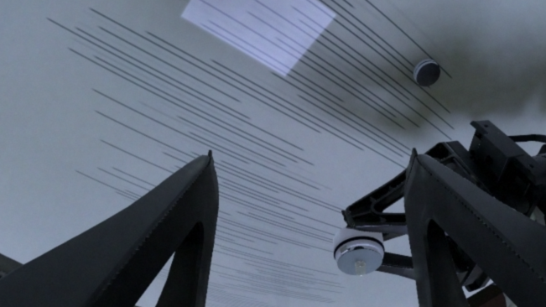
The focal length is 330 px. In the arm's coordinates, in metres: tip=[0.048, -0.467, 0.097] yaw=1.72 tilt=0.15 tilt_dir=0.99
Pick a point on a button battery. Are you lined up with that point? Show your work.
Button battery: at (424, 71)
Where the gripper would land: (277, 13)
Offset right in the picture ≈ 0.101 m
Offset up in the picture ≈ -0.040 m
Picture right, in the arm's axes = (cos(yaw), sin(yaw)) = (cos(1.72), sin(1.72)) = (-0.149, 0.989)
Picture up, in the arm's axes = (-sin(yaw), cos(yaw)) = (-0.989, -0.149)
Move = offset right × picture right + offset up × picture up = 0.101 × (-0.149, 0.989) + (-0.040) × (-0.989, -0.149) = (0.025, 0.106) m
New position = tip + move = (0.048, -0.467) + (0.025, 0.106) = (0.073, -0.361) m
Length of the move = √(0.025² + 0.106²) = 0.109 m
Lined up (within 0.02 m)? 0.109 ≥ 0.02, so no
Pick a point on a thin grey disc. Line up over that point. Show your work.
Thin grey disc: at (354, 262)
Where the gripper would land: (277, 13)
Offset right in the picture ≈ 0.028 m
Offset up in the picture ≈ -0.085 m
Picture right, in the arm's axes = (cos(yaw), sin(yaw)) = (cos(1.72), sin(1.72)) = (-0.149, 0.989)
Picture up, in the arm's axes = (-sin(yaw), cos(yaw)) = (-0.989, -0.149)
Move = offset right × picture right + offset up × picture up = 0.028 × (-0.149, 0.989) + (-0.085) × (-0.989, -0.149) = (0.080, 0.040) m
New position = tip + move = (0.048, -0.467) + (0.080, 0.040) = (0.128, -0.427) m
Length of the move = √(0.080² + 0.040²) = 0.089 m
Lined up before the move (within 0.02 m)? 0.089 ≥ 0.02, so no
